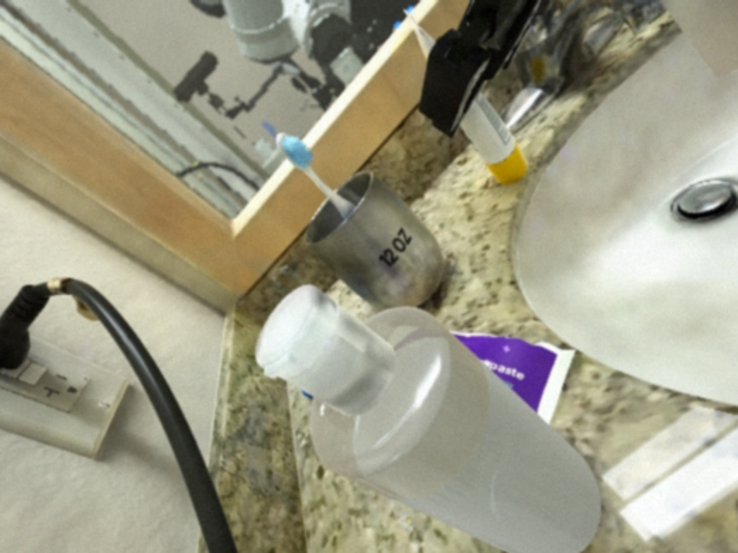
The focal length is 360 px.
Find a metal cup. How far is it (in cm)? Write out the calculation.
Position in the image: (383, 236)
Edges: (343, 281), (413, 212)
Apparent span = sqrt((413 - 343)**2 + (281 - 212)**2) = 98 px
Physical span ~ 8.0 cm
Distance = focal length * physical span / apparent span = 360 * 8.0 / 98 = 29.4 cm
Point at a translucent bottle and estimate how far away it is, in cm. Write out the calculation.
Position in the image: (527, 494)
Edges: (424, 513), (507, 385)
Apparent span = sqrt((507 - 424)**2 + (513 - 385)**2) = 153 px
Physical span ~ 5.0 cm
Distance = focal length * physical span / apparent span = 360 * 5.0 / 153 = 11.8 cm
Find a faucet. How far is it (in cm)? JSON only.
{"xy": [565, 55], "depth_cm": 32.5}
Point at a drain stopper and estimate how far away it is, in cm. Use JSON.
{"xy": [702, 203], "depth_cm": 34.4}
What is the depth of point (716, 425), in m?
0.146
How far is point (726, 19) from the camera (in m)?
0.115
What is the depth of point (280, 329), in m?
0.099
